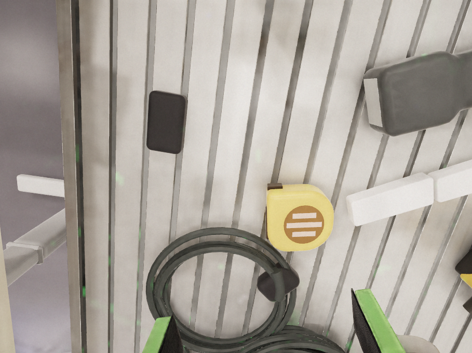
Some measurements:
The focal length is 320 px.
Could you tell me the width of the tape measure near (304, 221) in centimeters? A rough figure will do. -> 6 centimetres
